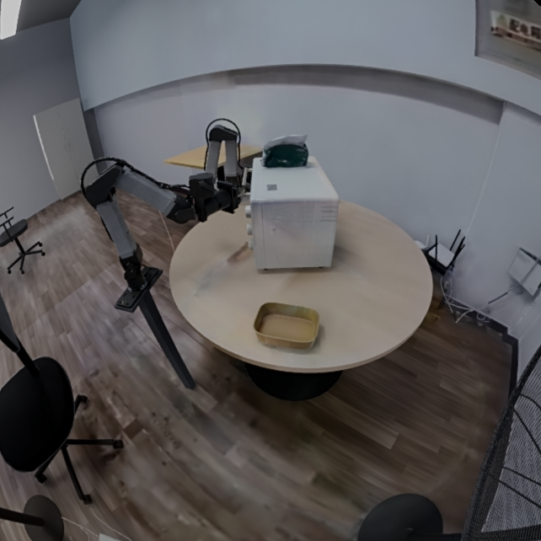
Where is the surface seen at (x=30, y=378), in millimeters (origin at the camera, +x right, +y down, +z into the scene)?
(-1145, 497, 843)

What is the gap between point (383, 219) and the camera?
3.921 ft

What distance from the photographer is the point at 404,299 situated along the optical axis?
31.35 inches

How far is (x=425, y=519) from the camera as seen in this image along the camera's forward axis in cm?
67.4

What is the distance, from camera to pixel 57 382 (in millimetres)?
848

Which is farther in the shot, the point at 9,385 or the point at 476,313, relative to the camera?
the point at 476,313

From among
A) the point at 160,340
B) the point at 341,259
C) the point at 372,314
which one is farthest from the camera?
the point at 160,340

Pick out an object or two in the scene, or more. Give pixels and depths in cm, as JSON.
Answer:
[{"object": "office chair", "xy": [23, 402], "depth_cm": 74.2}, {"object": "router", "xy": [441, 269], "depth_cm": 144.4}, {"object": "white toaster oven", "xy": [302, 227], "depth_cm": 79.4}, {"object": "yellow shallow dish", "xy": [277, 318], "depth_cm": 75.6}, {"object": "green tissue pack", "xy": [273, 151], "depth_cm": 88.6}]

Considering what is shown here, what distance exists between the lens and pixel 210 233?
1125 mm

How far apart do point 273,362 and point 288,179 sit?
1.837 ft

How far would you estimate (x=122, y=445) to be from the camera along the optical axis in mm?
1039

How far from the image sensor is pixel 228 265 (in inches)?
37.45

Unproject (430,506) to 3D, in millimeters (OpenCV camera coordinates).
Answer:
(740, 1057, 728)

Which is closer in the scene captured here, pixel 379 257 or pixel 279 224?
pixel 279 224

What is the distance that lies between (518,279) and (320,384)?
1.44m

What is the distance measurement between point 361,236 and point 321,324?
1.671ft

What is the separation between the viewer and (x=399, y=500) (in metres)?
0.79

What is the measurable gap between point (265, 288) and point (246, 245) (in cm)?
25.5
